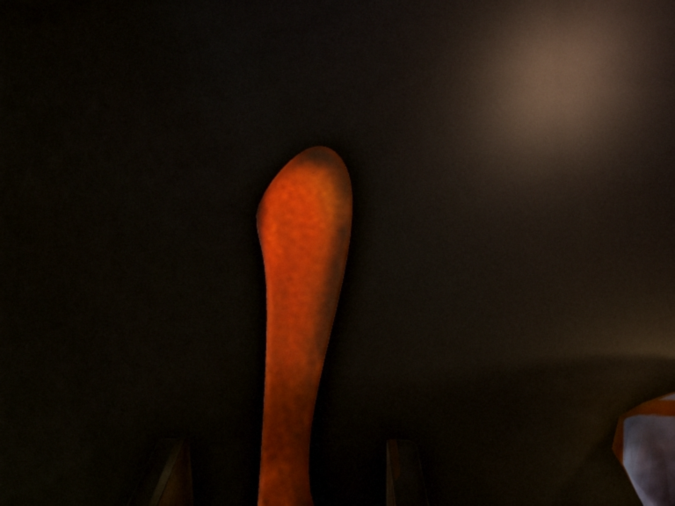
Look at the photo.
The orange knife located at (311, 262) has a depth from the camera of 0.16 metres.
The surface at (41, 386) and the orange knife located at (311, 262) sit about 0.08 metres from each other.
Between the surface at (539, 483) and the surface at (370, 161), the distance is 0.10 metres.
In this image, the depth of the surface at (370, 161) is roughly 0.17 metres.
